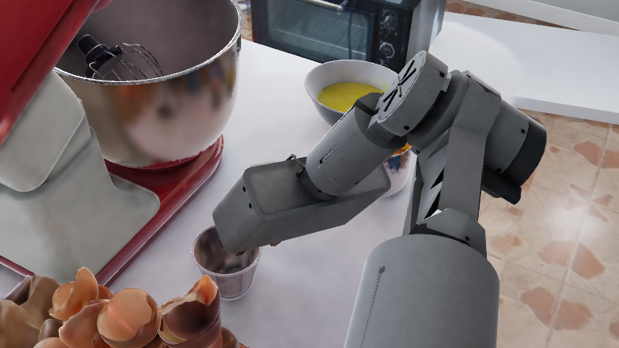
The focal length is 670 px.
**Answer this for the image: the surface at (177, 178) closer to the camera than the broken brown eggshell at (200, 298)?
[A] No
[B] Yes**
A

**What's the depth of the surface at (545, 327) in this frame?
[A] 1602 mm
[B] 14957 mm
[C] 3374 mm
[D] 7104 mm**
A

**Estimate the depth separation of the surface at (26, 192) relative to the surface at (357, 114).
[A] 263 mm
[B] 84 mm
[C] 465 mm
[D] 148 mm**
D

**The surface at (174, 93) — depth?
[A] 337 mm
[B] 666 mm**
B

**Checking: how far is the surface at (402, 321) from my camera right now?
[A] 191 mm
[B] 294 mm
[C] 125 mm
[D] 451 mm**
B

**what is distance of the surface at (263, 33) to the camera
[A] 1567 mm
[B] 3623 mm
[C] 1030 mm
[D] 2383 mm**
D

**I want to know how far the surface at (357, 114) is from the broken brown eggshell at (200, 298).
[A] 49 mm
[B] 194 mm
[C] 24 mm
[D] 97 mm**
B

